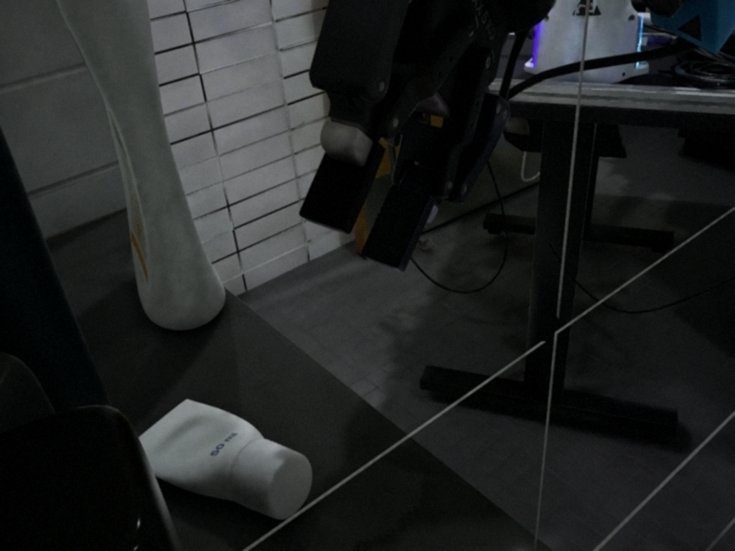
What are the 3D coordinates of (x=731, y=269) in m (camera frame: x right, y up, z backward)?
(1.046, 0.018, -1.991)

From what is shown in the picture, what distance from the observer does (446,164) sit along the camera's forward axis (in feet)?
1.024

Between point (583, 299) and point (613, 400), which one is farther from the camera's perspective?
point (583, 299)

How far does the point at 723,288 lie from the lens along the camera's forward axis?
1.922 meters

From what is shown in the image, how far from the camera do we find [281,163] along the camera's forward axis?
197.2 centimetres

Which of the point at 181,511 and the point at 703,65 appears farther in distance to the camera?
the point at 703,65

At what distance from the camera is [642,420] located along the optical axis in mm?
1456

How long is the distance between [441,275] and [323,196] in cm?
181.8

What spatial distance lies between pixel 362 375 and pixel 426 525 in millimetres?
1466

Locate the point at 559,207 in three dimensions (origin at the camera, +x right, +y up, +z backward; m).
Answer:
(0.345, 0.122, -1.245)

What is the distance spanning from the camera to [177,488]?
0.303m

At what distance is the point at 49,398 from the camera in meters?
0.215

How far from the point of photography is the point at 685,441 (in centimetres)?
149.1

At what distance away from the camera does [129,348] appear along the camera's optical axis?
1.274 feet

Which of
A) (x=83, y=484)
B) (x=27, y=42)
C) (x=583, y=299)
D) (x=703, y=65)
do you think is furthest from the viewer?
(x=583, y=299)

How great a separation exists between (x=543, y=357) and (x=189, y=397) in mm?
1195

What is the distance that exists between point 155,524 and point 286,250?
203.7 centimetres
